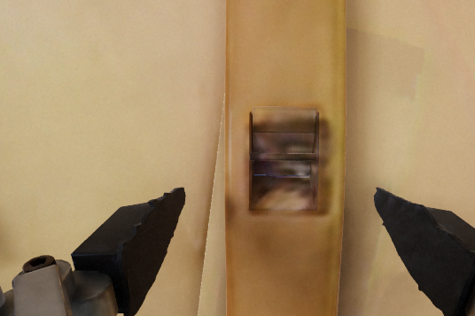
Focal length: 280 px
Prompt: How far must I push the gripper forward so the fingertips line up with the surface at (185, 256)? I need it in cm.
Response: 2.4

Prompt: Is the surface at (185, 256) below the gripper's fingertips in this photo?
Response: yes

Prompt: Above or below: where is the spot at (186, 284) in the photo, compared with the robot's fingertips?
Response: below

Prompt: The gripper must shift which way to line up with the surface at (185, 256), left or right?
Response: left

